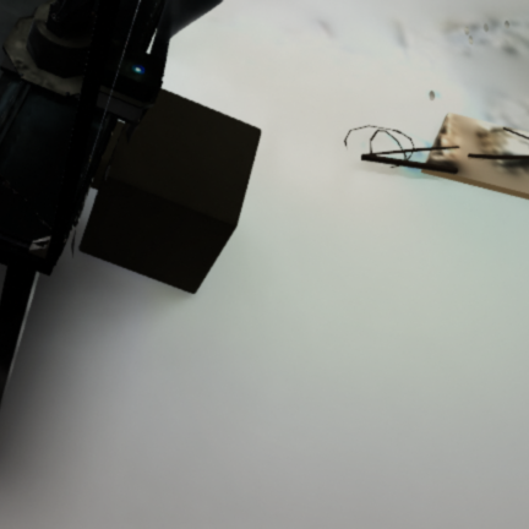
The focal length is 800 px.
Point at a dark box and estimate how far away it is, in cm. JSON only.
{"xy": [194, 187], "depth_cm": 200.7}
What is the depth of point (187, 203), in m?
1.974
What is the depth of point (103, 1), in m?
0.877
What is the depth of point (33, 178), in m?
1.381
